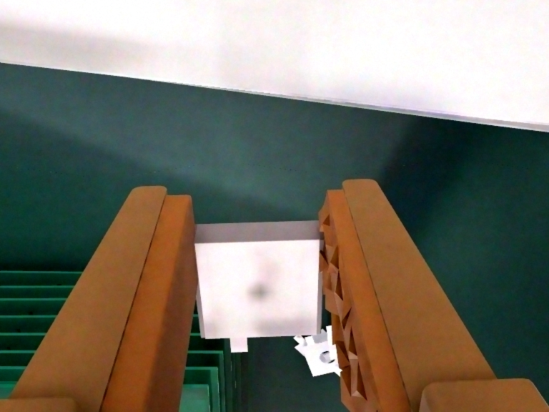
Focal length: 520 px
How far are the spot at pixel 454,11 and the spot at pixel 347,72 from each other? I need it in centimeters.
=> approx 2.4 centimetres
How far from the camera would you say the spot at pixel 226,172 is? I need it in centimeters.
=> 17.1 centimetres, roughly.
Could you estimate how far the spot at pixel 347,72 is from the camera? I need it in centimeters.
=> The depth is 10.9 centimetres.
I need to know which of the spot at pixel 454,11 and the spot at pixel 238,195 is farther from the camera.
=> Looks like the spot at pixel 238,195.
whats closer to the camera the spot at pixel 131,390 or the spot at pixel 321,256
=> Closer: the spot at pixel 131,390
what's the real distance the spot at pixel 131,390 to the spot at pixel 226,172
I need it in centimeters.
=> 13.5 centimetres
